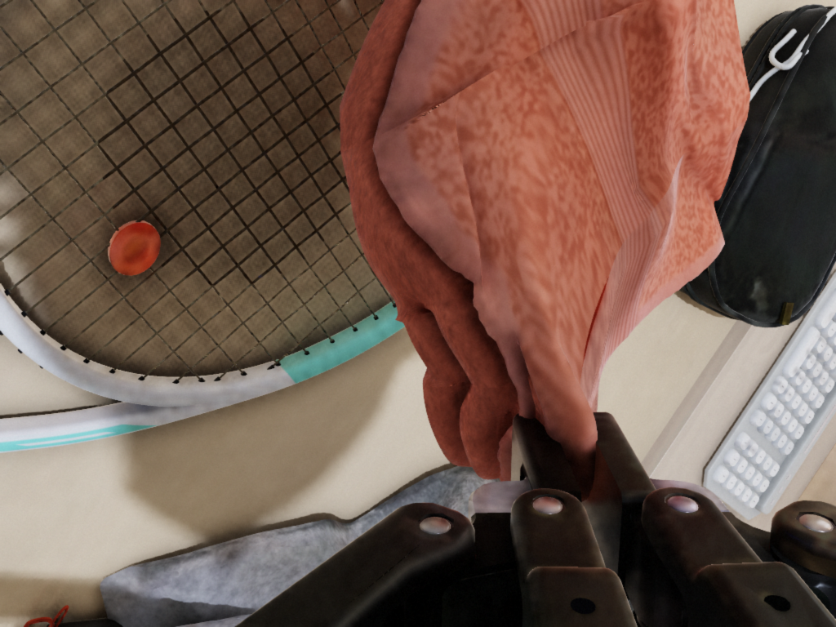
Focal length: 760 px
**What is the remaining forward travel for the fingers to reach the white cable at (762, 79)?**
about 372 mm

**Measure the sideways offset of the tennis racket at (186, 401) from the jaws.**
left: 147 mm

**How far should the end effector advance along its axis to be level with the tennis racket?**
about 200 mm

**how far is the white cable at (762, 79) off the gripper centerline, left or right?**
right: 199 mm

**How much higher or lower than the tool line is the white cable at (762, 79), as seen by the wrist camera?**
up: 83 mm

